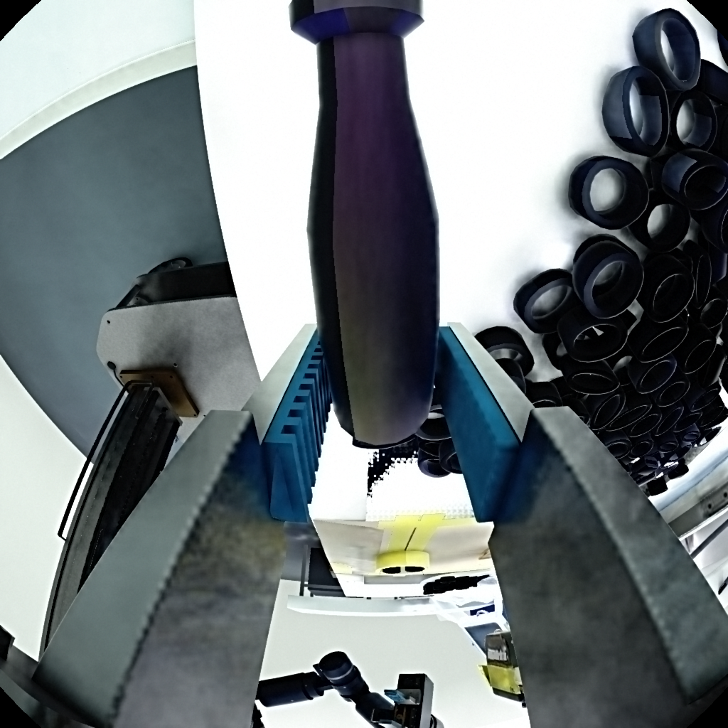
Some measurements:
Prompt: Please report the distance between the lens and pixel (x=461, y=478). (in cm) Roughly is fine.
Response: 27cm

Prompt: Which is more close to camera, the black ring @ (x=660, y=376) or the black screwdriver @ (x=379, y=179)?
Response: the black screwdriver

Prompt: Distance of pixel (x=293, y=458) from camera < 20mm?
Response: no

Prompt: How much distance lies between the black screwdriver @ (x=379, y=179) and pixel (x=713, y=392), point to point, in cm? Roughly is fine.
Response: 31cm

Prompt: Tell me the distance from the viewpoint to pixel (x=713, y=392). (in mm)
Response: 164mm

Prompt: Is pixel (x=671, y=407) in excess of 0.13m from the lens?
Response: yes

